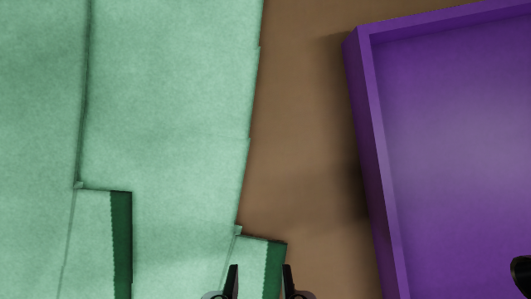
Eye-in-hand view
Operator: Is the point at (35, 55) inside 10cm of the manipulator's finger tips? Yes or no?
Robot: No
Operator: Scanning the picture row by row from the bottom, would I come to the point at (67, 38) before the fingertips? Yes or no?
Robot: No
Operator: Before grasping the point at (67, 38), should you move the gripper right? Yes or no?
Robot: No
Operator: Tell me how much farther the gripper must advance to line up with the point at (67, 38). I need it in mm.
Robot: 42mm
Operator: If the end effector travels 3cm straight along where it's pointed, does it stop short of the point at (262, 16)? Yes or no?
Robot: Yes
